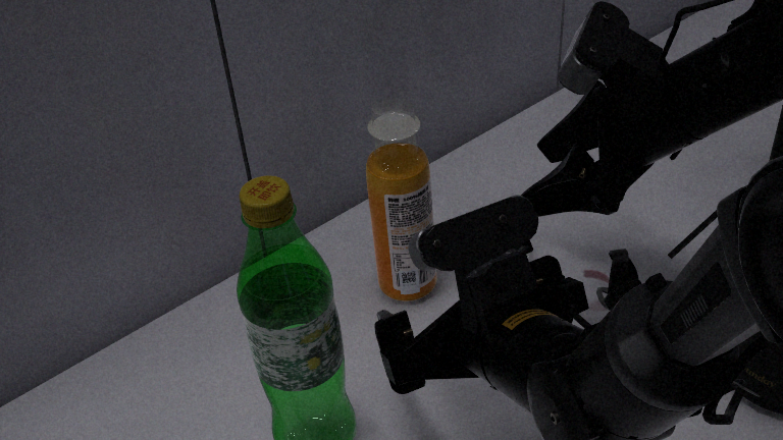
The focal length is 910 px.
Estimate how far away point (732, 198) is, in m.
0.26
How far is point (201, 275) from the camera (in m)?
0.82
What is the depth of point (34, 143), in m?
0.66
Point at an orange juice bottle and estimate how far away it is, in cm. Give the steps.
Pixel: (406, 171)
Endpoints: (369, 201), (432, 197)
Span in pixels = √((432 − 369)² + (201 − 197)²) = 63 px
Physical span ≈ 5.1 cm
Distance from the camera = focal length × physical span / span in pixels = 910 × 5.1 / 63 = 73.7 cm
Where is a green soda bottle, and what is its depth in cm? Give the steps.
Pixel: (306, 314)
Endpoints: (246, 334), (338, 318)
Span in pixels = √((338 − 246)² + (334 − 318)²) = 93 px
Physical span ≈ 6.0 cm
Distance from the camera = focal length × physical span / span in pixels = 910 × 6.0 / 93 = 58.7 cm
